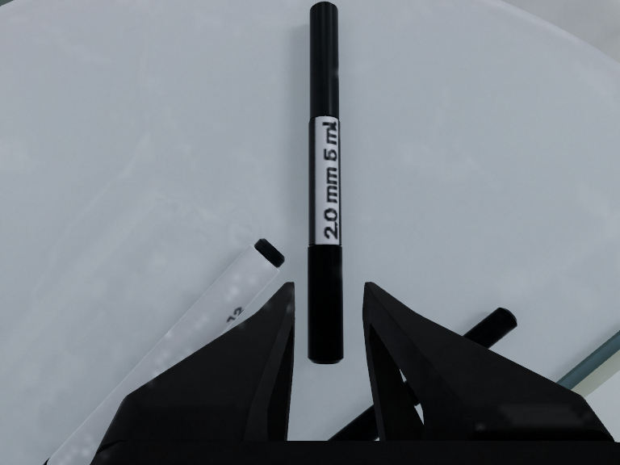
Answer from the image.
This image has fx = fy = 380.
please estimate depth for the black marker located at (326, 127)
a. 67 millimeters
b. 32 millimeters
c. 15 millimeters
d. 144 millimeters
d

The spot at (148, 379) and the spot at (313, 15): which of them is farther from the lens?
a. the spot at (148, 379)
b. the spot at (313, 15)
b

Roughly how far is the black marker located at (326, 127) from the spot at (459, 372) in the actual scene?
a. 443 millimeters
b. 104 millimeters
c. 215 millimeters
b

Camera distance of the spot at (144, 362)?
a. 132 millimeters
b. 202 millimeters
a

